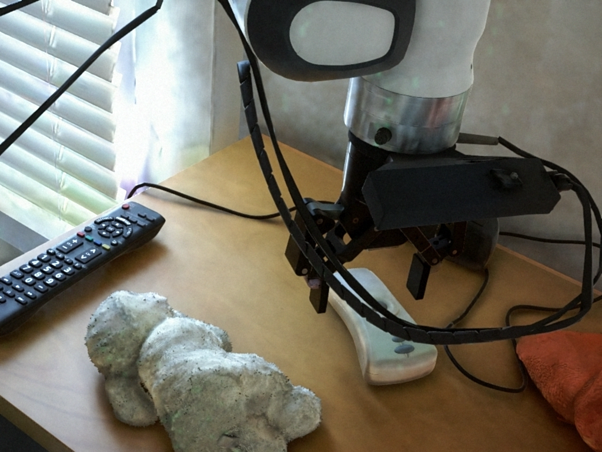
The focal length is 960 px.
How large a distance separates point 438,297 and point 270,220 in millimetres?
194

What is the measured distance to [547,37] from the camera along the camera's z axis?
35.45 inches

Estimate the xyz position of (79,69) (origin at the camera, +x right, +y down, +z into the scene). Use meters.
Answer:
(-0.153, -0.108, 0.664)

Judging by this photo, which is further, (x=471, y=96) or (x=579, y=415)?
(x=471, y=96)

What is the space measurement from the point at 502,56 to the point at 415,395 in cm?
35.3

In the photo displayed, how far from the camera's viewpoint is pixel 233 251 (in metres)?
0.931

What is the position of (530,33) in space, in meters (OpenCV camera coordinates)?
(0.217, -0.182, 0.909)

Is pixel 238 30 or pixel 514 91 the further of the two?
pixel 514 91

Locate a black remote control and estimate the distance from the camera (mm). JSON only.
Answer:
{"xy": [27, 292], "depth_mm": 814}

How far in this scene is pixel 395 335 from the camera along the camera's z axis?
686mm

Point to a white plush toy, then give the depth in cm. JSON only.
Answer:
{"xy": [200, 401], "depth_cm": 68.0}

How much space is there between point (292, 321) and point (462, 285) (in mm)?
177

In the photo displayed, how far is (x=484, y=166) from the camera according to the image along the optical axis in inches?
27.07

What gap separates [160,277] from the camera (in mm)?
888

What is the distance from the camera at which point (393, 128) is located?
2.251ft

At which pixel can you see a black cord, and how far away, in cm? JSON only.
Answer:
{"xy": [521, 364], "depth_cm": 82.5}

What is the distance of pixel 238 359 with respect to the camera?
0.714 metres

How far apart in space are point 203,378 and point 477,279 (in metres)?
0.348

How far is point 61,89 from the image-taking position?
0.657 metres

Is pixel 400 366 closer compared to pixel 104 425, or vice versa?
pixel 104 425
